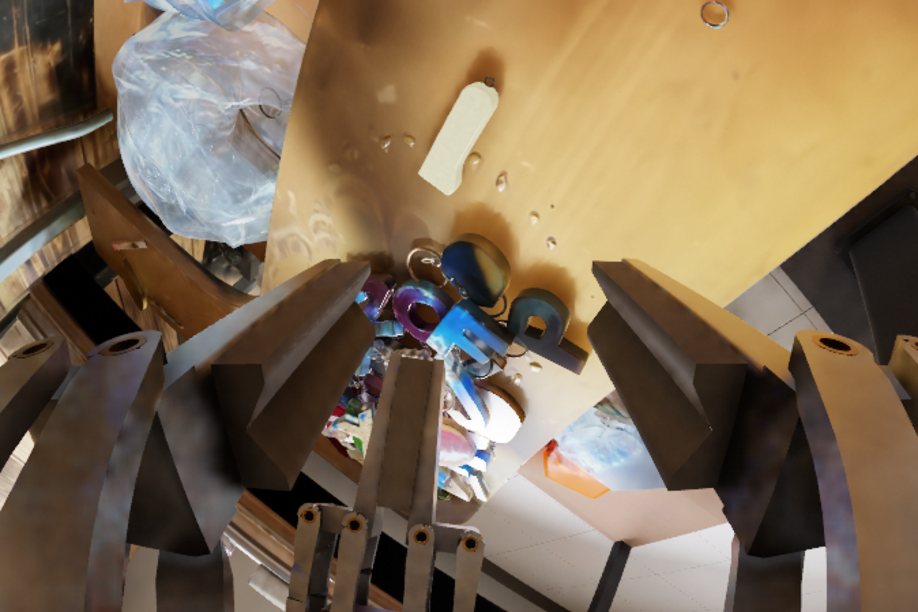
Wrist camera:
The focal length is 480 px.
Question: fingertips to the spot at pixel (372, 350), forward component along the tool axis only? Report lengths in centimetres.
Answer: Close to 17.4 centimetres.

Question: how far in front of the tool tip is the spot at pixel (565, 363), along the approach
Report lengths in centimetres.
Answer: Roughly 11.1 centimetres ahead of the tips.

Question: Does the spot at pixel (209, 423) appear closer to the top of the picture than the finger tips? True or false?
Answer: False.

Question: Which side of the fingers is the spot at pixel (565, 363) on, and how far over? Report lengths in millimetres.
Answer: Should be 43 millimetres to the right.

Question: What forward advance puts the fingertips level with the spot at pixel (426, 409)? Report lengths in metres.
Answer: 0.050 metres in the pointing direction.

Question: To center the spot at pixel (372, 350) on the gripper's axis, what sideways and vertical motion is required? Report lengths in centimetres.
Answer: Shift 7.3 centimetres to the left and 8.5 centimetres down.

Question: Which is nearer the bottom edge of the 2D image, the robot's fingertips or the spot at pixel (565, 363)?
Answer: The spot at pixel (565, 363) is closer to the bottom edge than the robot's fingertips.

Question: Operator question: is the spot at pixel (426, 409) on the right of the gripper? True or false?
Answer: false

